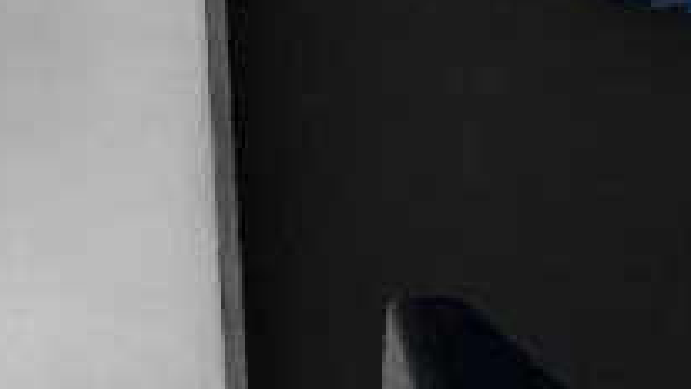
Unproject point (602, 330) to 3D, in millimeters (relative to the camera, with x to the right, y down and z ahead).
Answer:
(22, 12, 170)

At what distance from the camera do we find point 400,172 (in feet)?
0.55

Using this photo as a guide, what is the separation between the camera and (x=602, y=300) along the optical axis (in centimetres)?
17.0

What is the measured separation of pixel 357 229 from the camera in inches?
6.59

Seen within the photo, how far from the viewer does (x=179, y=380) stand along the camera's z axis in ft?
0.48

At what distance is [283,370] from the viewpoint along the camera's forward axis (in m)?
0.17

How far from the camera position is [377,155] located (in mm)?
167

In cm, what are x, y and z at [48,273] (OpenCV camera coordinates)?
(-2.2, 0.6, 14.5)

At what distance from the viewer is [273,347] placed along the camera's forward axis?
167 mm

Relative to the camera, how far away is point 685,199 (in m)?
0.17

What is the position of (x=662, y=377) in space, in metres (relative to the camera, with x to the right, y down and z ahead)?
(0.027, 0.016, 0.171)

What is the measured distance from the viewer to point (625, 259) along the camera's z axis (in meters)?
0.17

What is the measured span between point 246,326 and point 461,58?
0.097 feet
